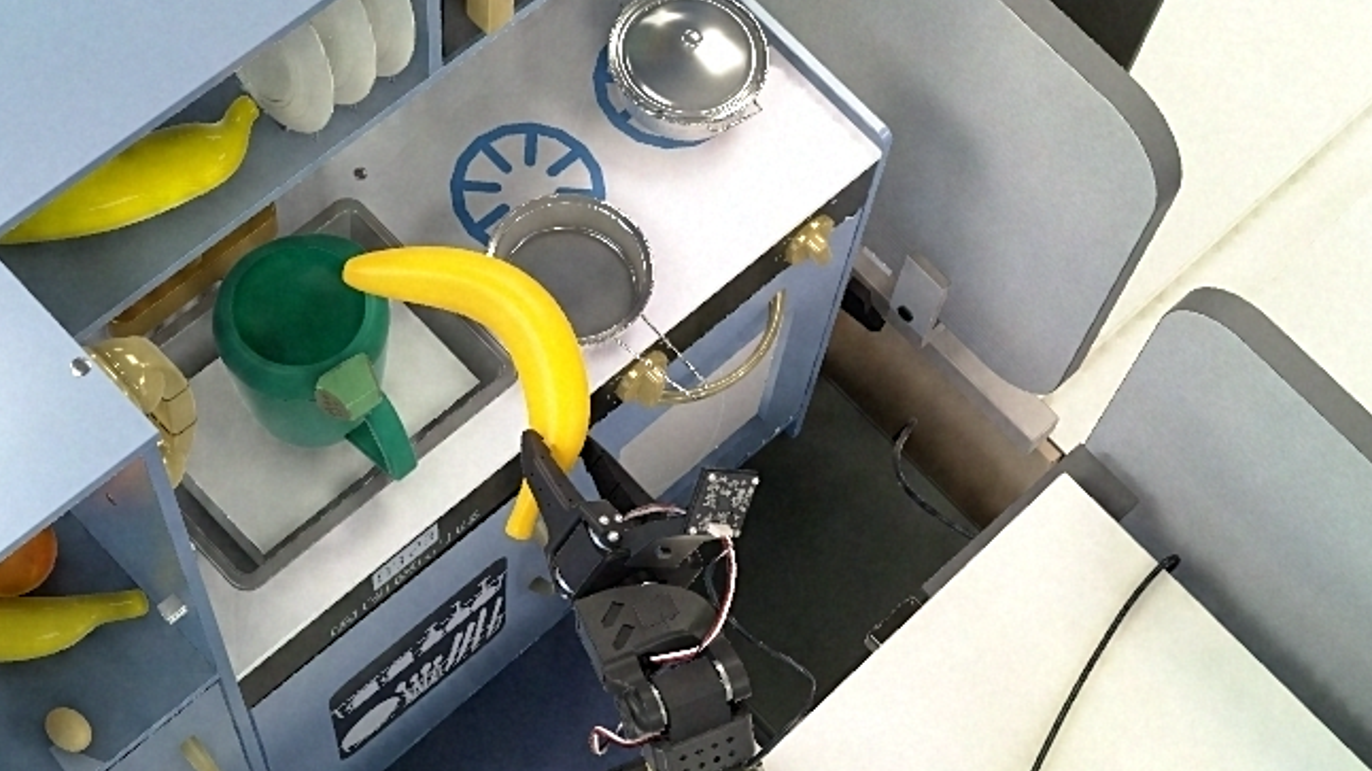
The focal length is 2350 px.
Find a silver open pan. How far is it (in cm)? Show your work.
Location: (587, 266)
Edges: (524, 203), (707, 385)
Size in pixels = √((707 - 524)² + (385 - 203)²) = 258 px
True size ≈ 16.0 cm
Depth = focal length × true size / size in pixels = 2350 × 16.0 / 258 = 145.7 cm
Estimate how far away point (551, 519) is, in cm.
117.3
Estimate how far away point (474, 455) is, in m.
1.373
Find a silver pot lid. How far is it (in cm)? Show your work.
Location: (695, 77)
Edges: (614, 54), (762, 54)
Size in pixels = 762 - 614 = 148 px
True size ≈ 9.2 cm
Depth = focal length × true size / size in pixels = 2350 × 9.2 / 148 = 146.1 cm
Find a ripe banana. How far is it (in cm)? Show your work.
Location: (529, 328)
Edges: (402, 248), (590, 412)
Size in pixels = √((590 - 402)² + (412 - 248)²) = 249 px
True size ≈ 12.7 cm
Depth = focal length × true size / size in pixels = 2350 × 12.7 / 249 = 119.9 cm
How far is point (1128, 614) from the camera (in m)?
1.559
